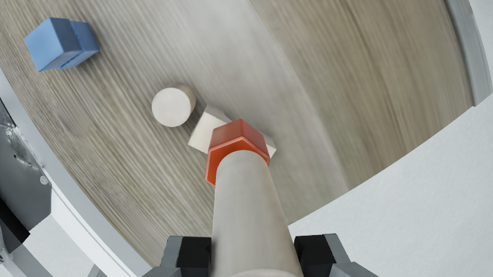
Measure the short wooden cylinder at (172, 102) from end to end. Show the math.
True size ~ 2.8 cm
Edge pixels: (160, 90), (188, 118)
Size in the image = sqrt((188 - 160)**2 + (118 - 90)**2) = 40 px
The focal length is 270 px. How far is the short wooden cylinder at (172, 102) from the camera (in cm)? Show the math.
Distance = focal length * true size / size in the image = 270 * 2.8 / 40 = 18.9 cm
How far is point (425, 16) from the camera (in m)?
0.184
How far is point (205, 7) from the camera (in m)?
0.189
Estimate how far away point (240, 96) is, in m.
0.216
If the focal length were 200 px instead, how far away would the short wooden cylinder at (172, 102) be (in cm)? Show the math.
Distance = focal length * true size / size in the image = 200 * 2.8 / 40 = 14.0 cm
